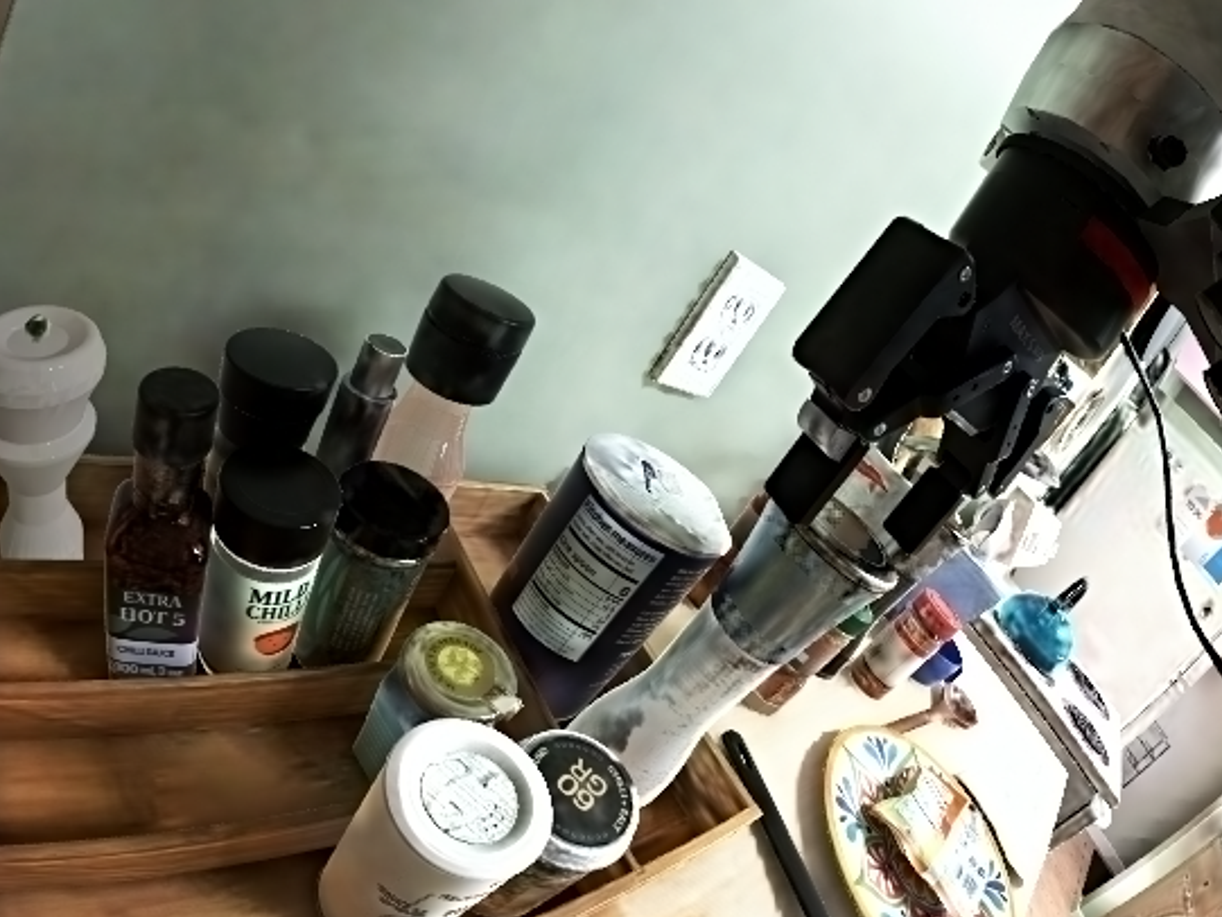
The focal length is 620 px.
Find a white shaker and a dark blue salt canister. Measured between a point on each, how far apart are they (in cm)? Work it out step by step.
White shaker: pixel (432, 839), depth ≈ 14.3 cm
Dark blue salt canister: pixel (615, 577), depth ≈ 27.6 cm
Difference across the image ≈ 7.9 cm
Depth difference = 27.6 - 14.3 = 13.3 cm
Straight-line distance = √(difference across the image² + depth difference²) = √(7.9² + 13.3²) = 15.5 cm
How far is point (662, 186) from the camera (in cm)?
32.9
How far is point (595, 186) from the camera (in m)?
0.311
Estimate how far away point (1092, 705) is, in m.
1.159
